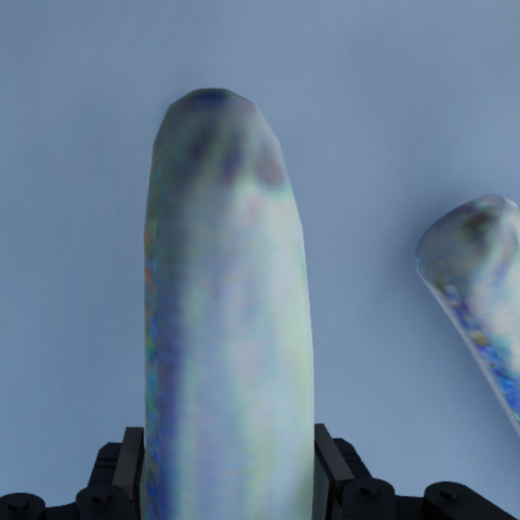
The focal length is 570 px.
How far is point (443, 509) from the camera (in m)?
0.105
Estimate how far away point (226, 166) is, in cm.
12.6
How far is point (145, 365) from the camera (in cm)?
13.9
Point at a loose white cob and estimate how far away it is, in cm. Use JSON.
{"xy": [212, 480], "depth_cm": 12.4}
